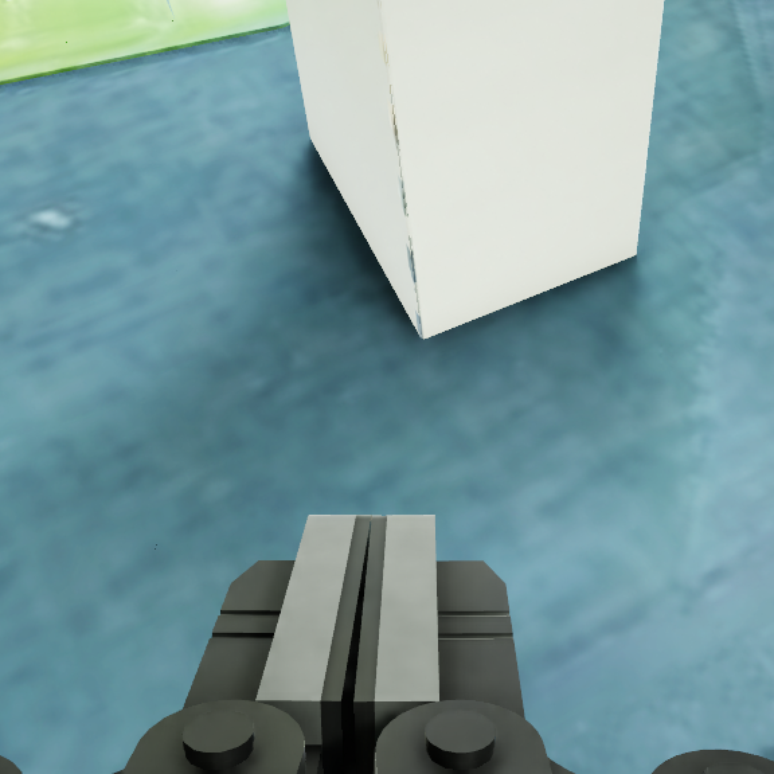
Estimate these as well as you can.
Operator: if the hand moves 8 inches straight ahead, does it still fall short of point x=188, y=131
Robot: yes
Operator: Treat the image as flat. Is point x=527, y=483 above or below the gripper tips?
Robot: above
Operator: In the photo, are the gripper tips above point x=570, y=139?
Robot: no
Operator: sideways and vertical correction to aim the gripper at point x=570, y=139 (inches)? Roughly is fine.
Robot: 2 inches right, 1 inch up
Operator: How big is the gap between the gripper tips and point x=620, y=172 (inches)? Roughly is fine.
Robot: 10 inches
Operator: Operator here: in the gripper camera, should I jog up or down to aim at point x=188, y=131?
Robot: up
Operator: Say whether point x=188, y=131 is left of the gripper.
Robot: yes
